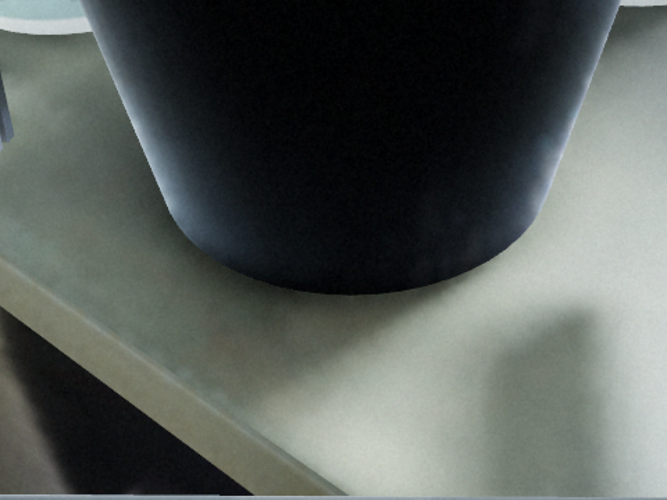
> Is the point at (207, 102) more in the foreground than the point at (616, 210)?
Yep
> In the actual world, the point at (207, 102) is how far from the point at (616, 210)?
6.7 centimetres
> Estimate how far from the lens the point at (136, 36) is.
9.8 centimetres
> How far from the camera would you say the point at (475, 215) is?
11.6 centimetres
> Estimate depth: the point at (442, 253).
11.9 centimetres
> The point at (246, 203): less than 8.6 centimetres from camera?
Nope
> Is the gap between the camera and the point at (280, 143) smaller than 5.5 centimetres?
Nope
